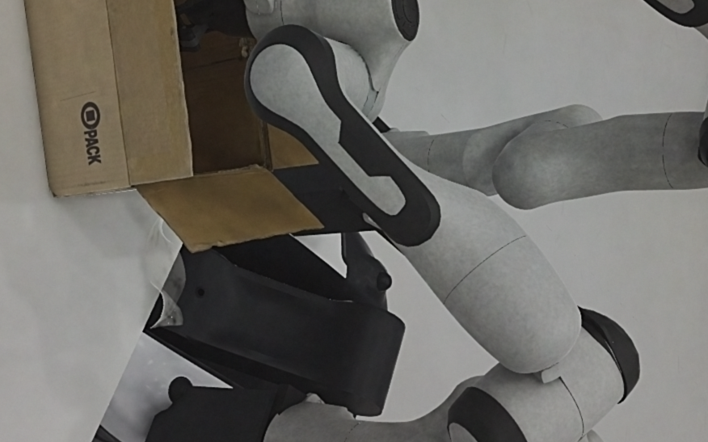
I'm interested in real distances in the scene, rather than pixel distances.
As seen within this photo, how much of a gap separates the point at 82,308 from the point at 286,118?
46.1cm

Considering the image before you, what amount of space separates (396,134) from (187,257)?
1.519ft

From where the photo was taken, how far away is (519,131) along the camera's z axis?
1.58 metres

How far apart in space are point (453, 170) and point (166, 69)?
62.8cm

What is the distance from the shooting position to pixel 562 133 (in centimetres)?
145.9

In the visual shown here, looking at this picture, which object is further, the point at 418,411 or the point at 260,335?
the point at 418,411

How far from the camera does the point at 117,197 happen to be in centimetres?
133.8

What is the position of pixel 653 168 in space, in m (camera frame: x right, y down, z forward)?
(0.414, -0.073, 1.398)

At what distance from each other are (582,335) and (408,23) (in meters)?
0.36

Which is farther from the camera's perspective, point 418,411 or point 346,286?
point 418,411

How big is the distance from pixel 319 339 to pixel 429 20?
1.35 meters

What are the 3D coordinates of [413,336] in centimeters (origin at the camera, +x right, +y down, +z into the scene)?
(16.4, 31.8, 278.8)

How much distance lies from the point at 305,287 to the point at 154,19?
1.03 meters

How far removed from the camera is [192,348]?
1886 millimetres

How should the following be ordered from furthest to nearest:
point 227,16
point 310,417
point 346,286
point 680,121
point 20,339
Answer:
point 346,286 → point 310,417 → point 680,121 → point 20,339 → point 227,16

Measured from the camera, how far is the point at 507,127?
5.217 ft

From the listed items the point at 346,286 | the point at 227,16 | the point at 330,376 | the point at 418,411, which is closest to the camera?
the point at 227,16

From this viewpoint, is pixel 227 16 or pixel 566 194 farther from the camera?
pixel 566 194

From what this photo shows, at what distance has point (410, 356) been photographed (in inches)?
109.05

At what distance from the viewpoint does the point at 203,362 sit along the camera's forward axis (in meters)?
2.00

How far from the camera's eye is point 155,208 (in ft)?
3.75

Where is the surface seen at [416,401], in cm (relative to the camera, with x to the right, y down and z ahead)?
(17.2, 49.4, 277.7)

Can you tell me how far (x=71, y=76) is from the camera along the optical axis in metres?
1.20
